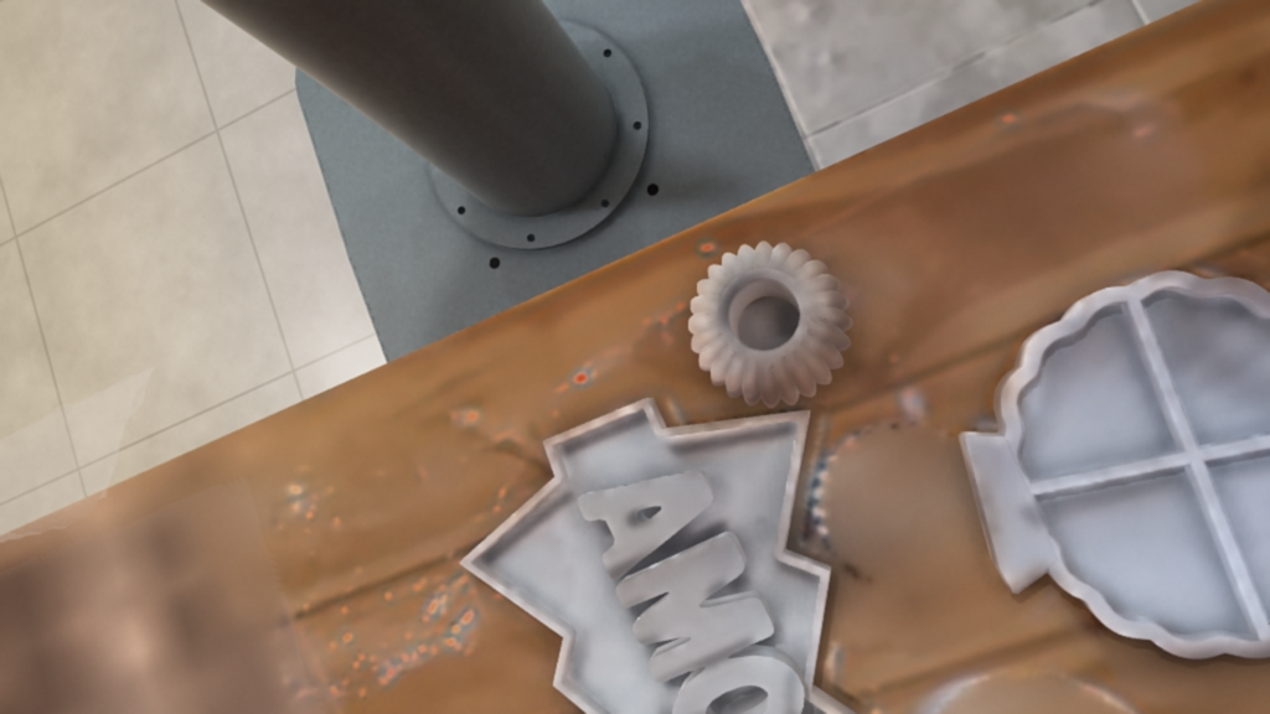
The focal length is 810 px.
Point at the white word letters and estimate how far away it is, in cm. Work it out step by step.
Position in the image: (691, 577)
Opposite edges: (651, 673), (773, 617)
Apparent size = sqrt((773 - 651)^2 + (673 - 617)^2) = 134 px
Physical size: about 4.5 cm
Depth = focal length * physical size / apparent size = 810 * 4.5 / 134 = 27.2 cm
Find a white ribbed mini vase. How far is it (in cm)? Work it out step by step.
Position in the image: (757, 337)
Opposite edges: (761, 399), (780, 243)
Apparent size = sqrt((780 - 761)^2 + (399 - 243)^2) = 157 px
Physical size: about 5.1 cm
Depth = focal length * physical size / apparent size = 810 * 5.1 / 157 = 26.3 cm
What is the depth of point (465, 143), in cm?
65.4
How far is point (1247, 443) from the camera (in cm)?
23.7
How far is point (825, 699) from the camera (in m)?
0.267
